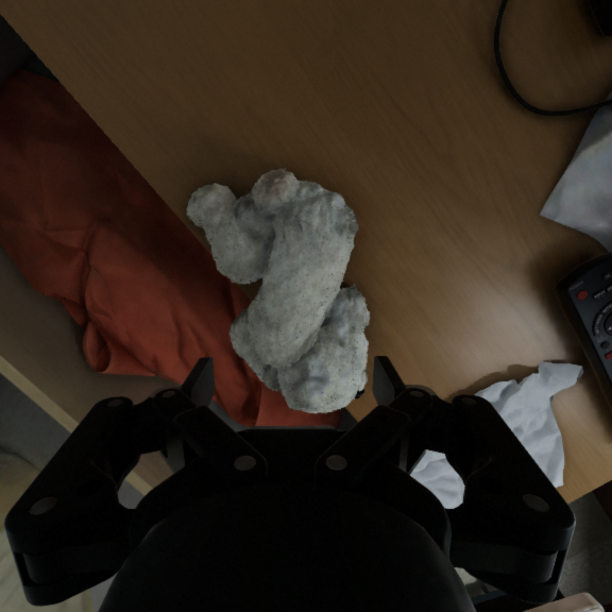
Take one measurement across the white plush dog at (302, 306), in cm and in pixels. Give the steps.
Actual size ≈ 16.8 cm
Opposite edges: (258, 177), (338, 408)
Size in pixels = √((338 - 258)² + (408 - 177)²) = 244 px
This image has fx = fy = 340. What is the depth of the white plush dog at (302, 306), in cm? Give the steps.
Distance from the camera = focal length · actual size / size in pixels = 340 · 16.8 / 244 = 23.4 cm
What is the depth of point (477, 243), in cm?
28.2
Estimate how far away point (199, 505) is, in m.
0.062
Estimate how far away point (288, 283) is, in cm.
22.0
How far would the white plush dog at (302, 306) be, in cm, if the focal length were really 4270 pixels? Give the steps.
Distance from the camera = focal length · actual size / size in pixels = 4270 · 16.8 / 244 = 294.0 cm
